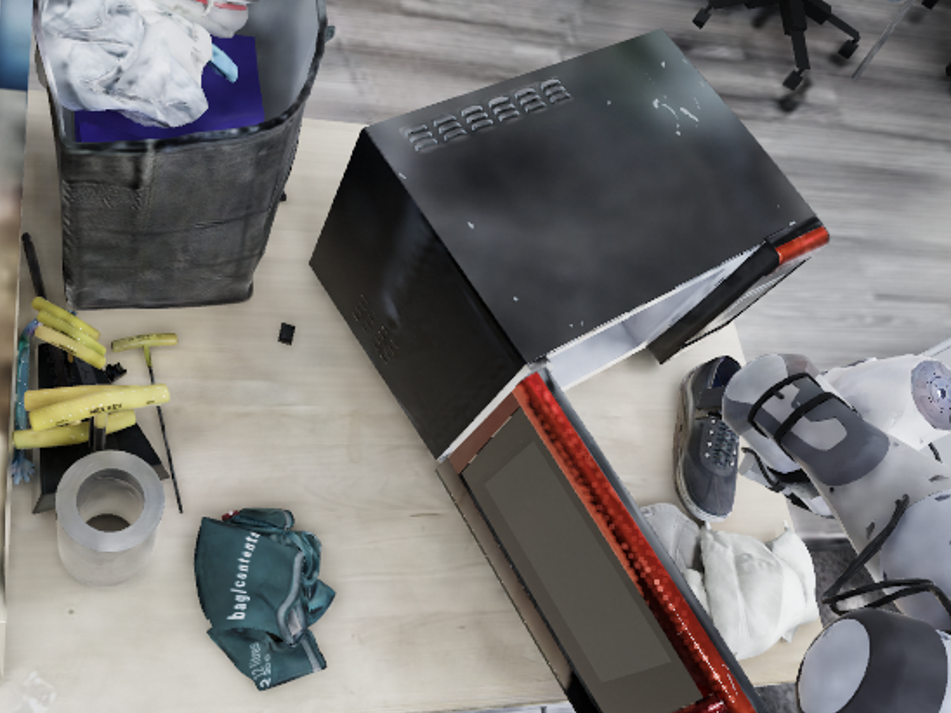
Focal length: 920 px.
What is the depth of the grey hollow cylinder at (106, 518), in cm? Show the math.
Actual size ~ 9.6 cm
Edge pixels: (55, 518), (160, 518)
Size in the image = 160 - 55 = 105 px
Distance from the camera = focal length * actual size / size in the image = 920 * 9.6 / 105 = 84.1 cm
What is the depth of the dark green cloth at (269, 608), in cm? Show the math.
Actual size ~ 19.6 cm
Edge pixels: (245, 508), (288, 681)
Size in the image = sqrt((288 - 245)**2 + (681 - 508)**2) = 178 px
Distance from the camera = focal length * actual size / size in the image = 920 * 19.6 / 178 = 101.3 cm
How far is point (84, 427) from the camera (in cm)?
99.2
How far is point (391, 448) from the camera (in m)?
1.148
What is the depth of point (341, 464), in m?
1.121
